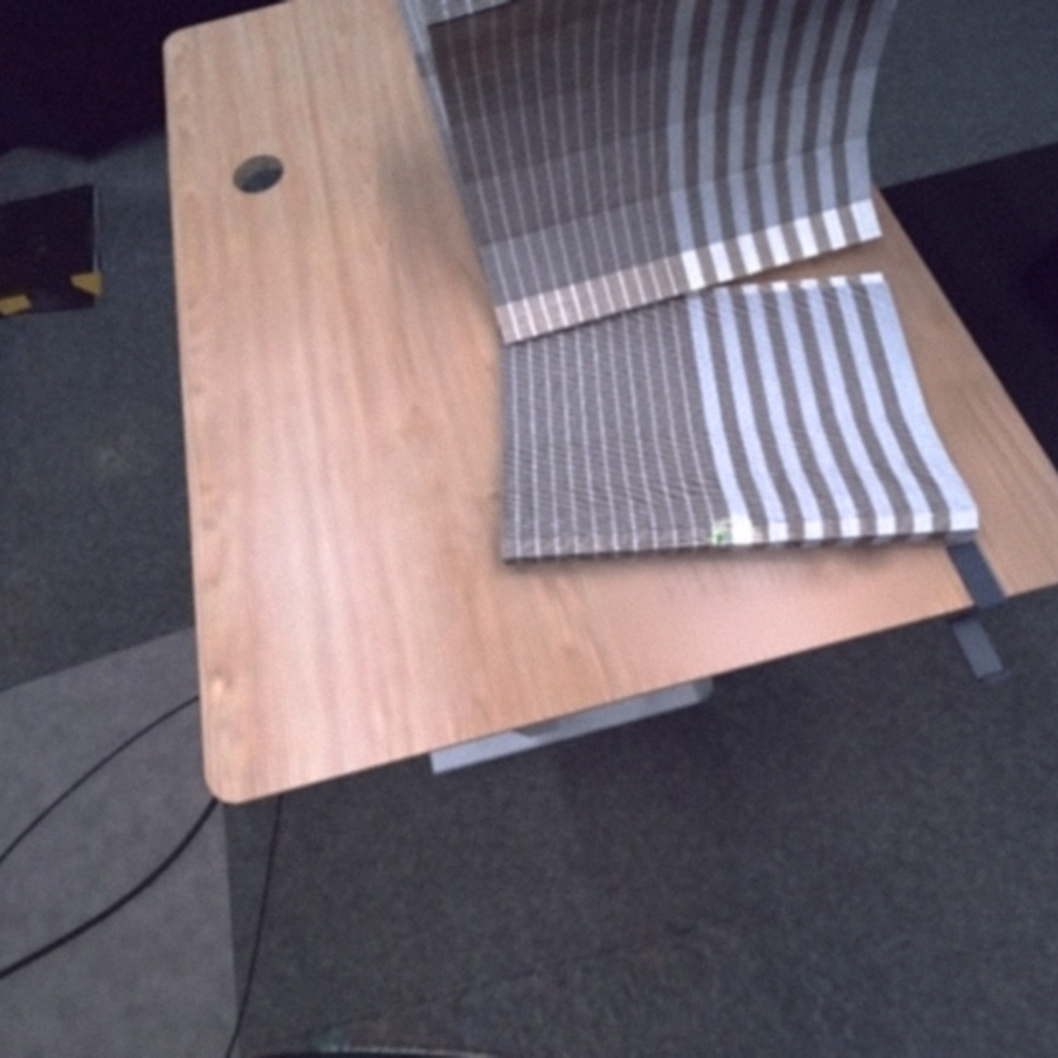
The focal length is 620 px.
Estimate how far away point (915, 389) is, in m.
0.444
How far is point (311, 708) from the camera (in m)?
0.408
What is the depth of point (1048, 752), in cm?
91.8
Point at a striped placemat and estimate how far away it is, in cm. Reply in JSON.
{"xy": [797, 382], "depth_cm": 45.4}
